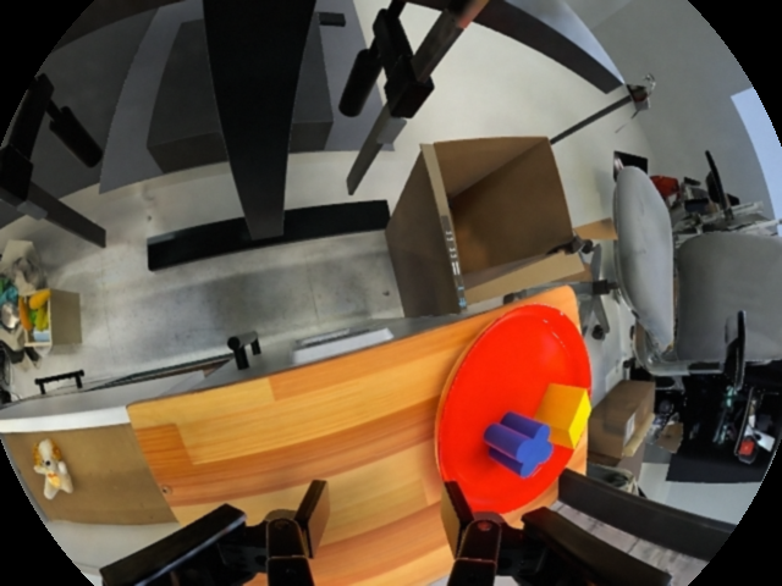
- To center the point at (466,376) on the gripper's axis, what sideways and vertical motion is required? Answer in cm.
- Right by 6 centimeters, then up by 5 centimeters.
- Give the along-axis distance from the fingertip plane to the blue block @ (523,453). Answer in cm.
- 5 centimeters.
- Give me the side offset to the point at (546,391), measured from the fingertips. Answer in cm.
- Right by 14 centimeters.
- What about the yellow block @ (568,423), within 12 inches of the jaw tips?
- Yes.
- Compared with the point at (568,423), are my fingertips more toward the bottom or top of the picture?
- Bottom.
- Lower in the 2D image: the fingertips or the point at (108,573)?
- The point at (108,573).
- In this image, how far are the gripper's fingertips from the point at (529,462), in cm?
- 11 centimeters.
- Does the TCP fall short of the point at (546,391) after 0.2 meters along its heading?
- No.
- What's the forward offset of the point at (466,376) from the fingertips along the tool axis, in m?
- 0.07 meters.
